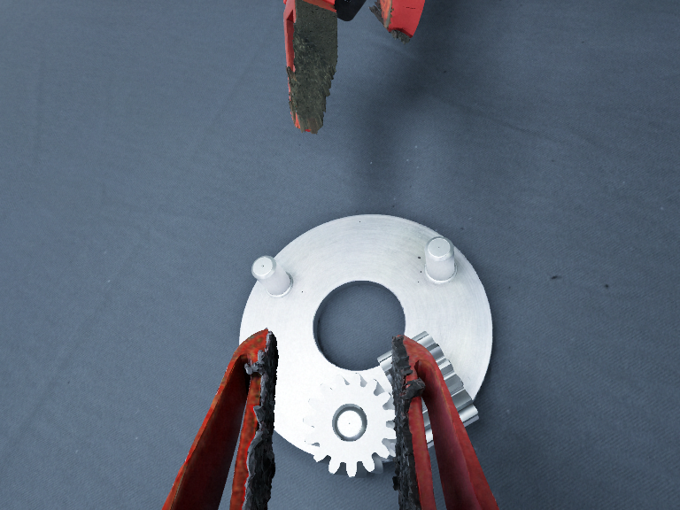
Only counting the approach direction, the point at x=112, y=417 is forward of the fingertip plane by 8.1 cm.
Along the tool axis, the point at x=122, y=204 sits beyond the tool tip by 21.7 cm.
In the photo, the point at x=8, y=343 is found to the left of the gripper.
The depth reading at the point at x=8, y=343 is 29.6 cm.
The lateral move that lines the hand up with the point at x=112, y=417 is 13.1 cm left.
